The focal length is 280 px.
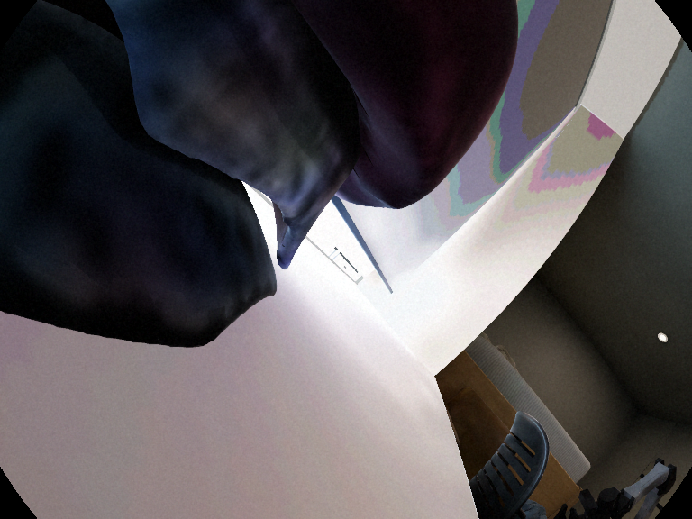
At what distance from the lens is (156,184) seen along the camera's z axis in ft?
0.13

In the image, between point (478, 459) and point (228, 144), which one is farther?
point (478, 459)

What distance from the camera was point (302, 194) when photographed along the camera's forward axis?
8.4 cm

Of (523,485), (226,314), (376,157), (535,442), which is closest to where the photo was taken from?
(226,314)

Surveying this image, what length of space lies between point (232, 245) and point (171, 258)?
0.87 inches

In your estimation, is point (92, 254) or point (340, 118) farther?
point (340, 118)

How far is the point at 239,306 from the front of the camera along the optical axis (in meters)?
0.07

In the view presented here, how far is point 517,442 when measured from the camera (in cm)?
40.8

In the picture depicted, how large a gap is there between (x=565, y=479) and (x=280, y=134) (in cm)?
237.9

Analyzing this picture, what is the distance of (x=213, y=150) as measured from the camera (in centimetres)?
4.3

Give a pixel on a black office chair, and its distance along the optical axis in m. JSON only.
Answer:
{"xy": [535, 436], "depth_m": 0.361}

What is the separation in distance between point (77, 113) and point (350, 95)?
0.236 feet

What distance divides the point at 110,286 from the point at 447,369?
5.878 ft

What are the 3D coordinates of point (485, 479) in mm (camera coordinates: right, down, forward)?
(295, 467, 405)

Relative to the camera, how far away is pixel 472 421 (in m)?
1.24

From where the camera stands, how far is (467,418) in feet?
4.11

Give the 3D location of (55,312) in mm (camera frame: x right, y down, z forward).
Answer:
(-40, 7, 23)

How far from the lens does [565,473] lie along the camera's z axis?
105.7cm
